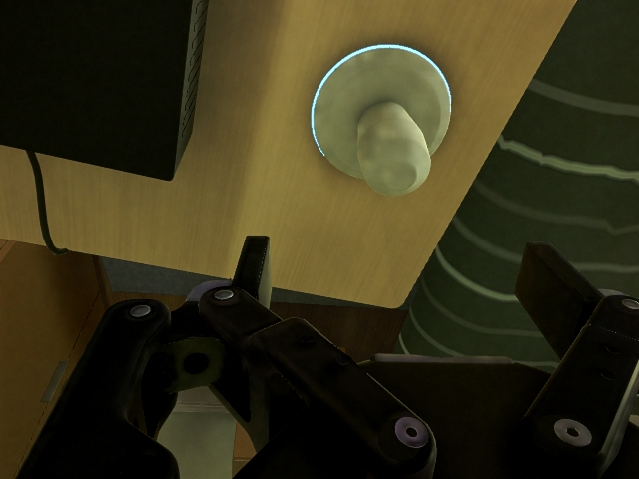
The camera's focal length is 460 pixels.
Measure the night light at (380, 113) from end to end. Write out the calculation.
Physical size: about 12.2 cm
Edge pixels: (354, 176), (408, 48)
Size in pixels = sqrt((408 - 354)^2 + (176 - 48)^2) = 139 px
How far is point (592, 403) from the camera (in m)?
0.08
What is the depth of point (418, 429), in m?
0.07
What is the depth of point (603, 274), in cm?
132.6
